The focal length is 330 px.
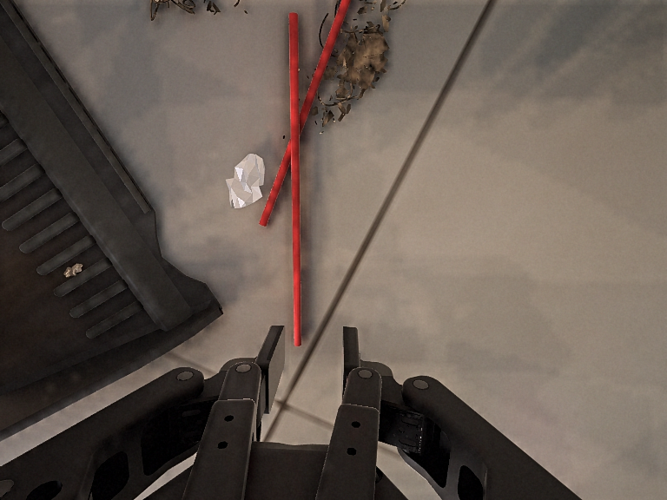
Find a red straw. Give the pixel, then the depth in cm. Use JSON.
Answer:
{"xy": [294, 203], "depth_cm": 21.7}

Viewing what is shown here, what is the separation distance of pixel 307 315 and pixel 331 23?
0.193m

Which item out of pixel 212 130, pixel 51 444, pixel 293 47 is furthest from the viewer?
pixel 212 130

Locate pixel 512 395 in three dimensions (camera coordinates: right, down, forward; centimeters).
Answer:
(13.7, 11.1, 25.3)

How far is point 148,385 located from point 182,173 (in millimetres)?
158

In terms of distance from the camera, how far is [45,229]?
225mm

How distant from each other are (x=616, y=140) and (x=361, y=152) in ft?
0.545

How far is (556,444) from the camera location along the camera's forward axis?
0.854ft

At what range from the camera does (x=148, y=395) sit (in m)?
0.101

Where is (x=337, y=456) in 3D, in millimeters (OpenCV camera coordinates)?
(1, 48, 77)

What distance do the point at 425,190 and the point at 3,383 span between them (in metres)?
0.346

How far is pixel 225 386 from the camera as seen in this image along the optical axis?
107mm

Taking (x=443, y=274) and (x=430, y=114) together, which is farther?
(x=443, y=274)

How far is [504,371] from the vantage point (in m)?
0.249

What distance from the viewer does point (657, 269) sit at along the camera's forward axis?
232 millimetres

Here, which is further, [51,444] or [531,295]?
[531,295]

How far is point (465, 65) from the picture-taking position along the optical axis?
0.684 feet

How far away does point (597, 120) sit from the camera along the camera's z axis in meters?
0.214
